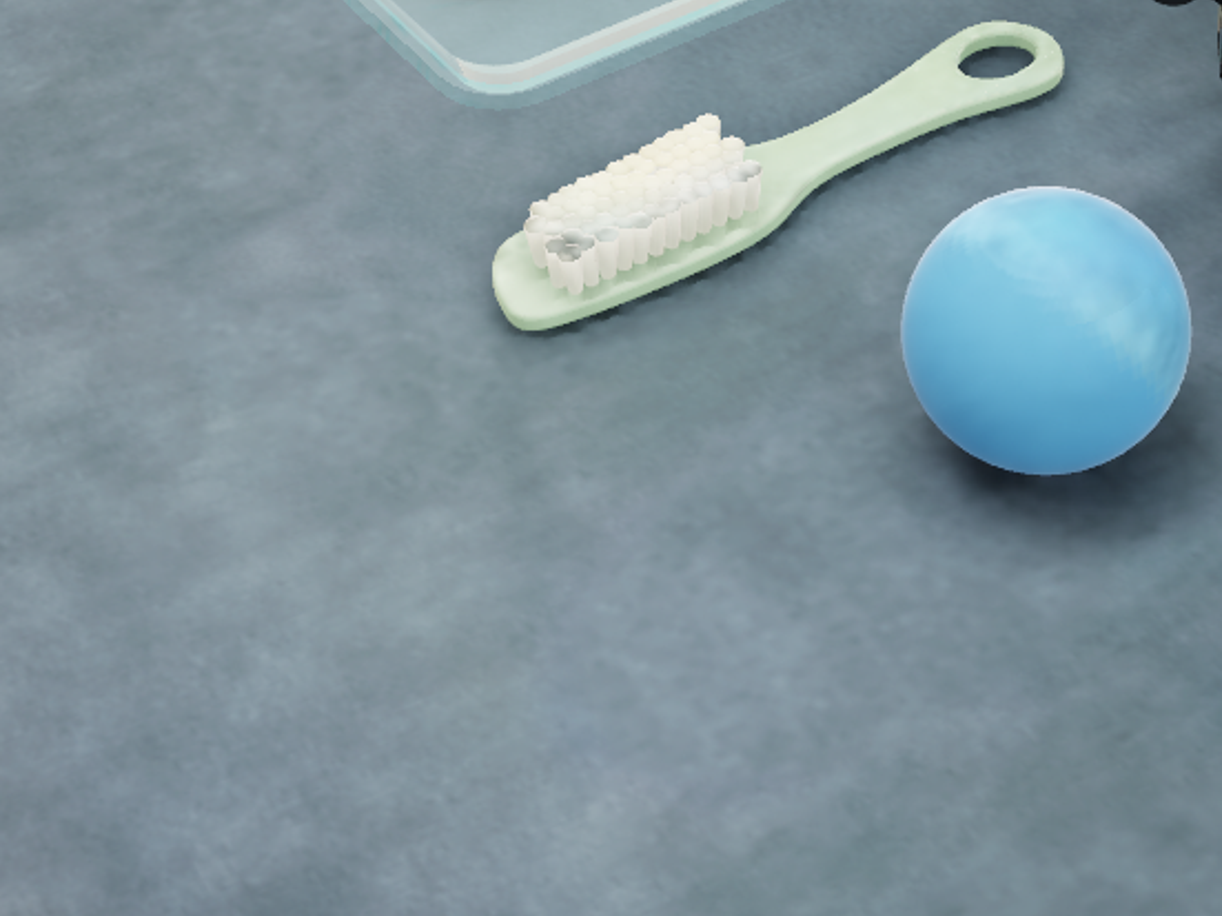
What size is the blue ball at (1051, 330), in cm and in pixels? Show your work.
Physical size ≈ 6.1 cm
Endpoints: (900, 330), (1190, 330)
Size in the image = 1190 - 900 = 290 px
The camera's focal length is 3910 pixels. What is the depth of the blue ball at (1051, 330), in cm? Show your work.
Distance from the camera = focal length × physical size / size in the image = 3910 × 6.1 / 290 = 82.2 cm
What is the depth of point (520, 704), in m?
0.818
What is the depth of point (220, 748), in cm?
81.3
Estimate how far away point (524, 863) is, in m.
0.785
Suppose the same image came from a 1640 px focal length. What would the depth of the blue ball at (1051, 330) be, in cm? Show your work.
Distance from the camera = focal length × physical size / size in the image = 1640 × 6.1 / 290 = 34.5 cm
